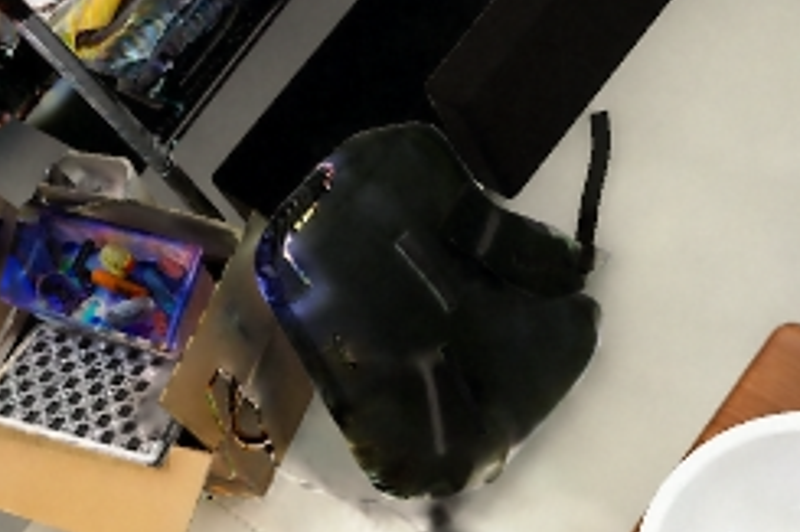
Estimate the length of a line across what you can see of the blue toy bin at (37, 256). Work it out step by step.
Actual span ≈ 15.0 cm
Opposite edges: (94, 332), (123, 225)
Apparent span = sqrt((123 - 94)^2 + (332 - 225)^2) = 111 px
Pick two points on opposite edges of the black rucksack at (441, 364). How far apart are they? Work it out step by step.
Actual span ≈ 46.1 cm
Opposite edges: (428, 124), (449, 498)
Apparent span = sqrt((449 - 428)^2 + (498 - 124)^2) = 375 px
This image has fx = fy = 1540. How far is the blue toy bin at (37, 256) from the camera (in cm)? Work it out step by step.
Depth = focal length * actual span / apparent span = 1540 * 15.0 / 111 = 208.1 cm
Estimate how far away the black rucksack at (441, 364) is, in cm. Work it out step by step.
Depth = focal length * actual span / apparent span = 1540 * 46.1 / 375 = 189.3 cm
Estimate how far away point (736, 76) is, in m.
2.12
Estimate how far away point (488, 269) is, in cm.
188.7
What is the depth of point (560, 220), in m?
2.11
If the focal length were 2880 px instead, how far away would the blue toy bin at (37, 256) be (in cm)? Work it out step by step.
Depth = focal length * actual span / apparent span = 2880 * 15.0 / 111 = 389.2 cm
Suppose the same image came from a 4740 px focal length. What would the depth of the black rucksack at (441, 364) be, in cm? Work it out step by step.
Depth = focal length * actual span / apparent span = 4740 * 46.1 / 375 = 582.7 cm
